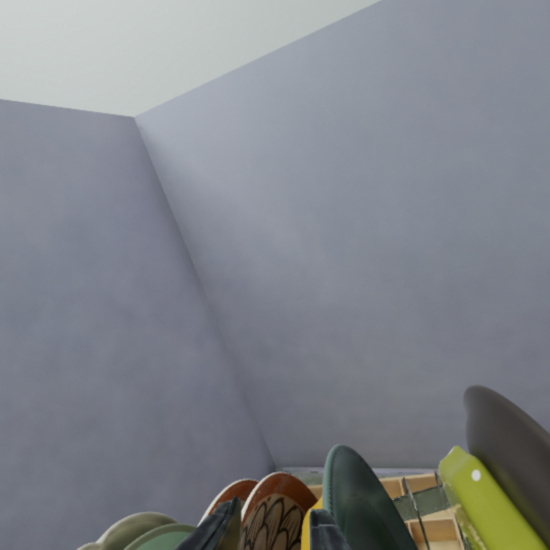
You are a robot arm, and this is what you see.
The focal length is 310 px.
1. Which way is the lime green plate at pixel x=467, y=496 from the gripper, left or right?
right
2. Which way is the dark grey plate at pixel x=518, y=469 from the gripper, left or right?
right
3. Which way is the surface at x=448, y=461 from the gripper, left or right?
right
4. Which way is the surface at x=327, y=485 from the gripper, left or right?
right
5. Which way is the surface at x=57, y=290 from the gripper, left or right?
left
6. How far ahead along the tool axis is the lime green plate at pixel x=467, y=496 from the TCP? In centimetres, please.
Roughly 5.6 centimetres ahead of the tips.
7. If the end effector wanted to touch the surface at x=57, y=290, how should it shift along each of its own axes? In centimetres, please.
Using the gripper's own axes, the move from the fingertips to the surface at x=57, y=290 is 30.7 centimetres to the left, 7.0 centimetres down and 30.6 centimetres forward.
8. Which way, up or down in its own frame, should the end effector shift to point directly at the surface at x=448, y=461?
To aim directly at the surface at x=448, y=461, the end effector must shift, in its own frame, down.
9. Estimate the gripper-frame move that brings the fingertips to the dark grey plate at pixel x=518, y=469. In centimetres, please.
You'd move 10.7 centimetres to the right, 4.5 centimetres down and 4.3 centimetres forward.
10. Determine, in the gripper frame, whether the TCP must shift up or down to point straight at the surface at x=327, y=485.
In gripper coordinates, the vertical direction toward the surface at x=327, y=485 is down.
